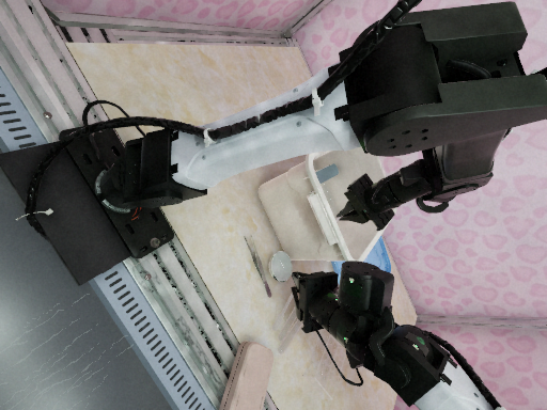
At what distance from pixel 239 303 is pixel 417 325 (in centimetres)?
94.2

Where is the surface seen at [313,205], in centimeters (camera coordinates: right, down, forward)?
(7.0, 0.1, 47.7)

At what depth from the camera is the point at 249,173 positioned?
61.5 centimetres

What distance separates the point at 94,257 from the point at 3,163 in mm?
147

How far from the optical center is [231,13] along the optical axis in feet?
2.336

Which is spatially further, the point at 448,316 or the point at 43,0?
the point at 448,316

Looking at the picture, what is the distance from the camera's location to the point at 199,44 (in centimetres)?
61.6

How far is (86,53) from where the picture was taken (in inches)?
16.73

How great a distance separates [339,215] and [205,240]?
28.3cm

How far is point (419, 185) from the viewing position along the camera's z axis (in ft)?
1.421

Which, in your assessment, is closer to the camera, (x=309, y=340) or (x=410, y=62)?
(x=410, y=62)

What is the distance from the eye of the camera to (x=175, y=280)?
441mm

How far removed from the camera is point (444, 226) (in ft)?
3.069

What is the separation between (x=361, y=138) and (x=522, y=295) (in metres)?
1.047

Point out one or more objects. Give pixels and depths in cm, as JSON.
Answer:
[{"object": "white porcelain dish", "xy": [281, 259], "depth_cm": 61.1}, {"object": "pink pencil case", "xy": [253, 372], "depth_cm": 46.5}, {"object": "metal tweezers", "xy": [260, 270], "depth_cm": 55.7}]

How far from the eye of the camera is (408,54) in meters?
0.197

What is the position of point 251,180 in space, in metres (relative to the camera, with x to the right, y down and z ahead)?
(-0.049, -0.054, 0.615)

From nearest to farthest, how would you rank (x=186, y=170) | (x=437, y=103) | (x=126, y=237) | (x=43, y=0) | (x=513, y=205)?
1. (x=437, y=103)
2. (x=186, y=170)
3. (x=126, y=237)
4. (x=43, y=0)
5. (x=513, y=205)
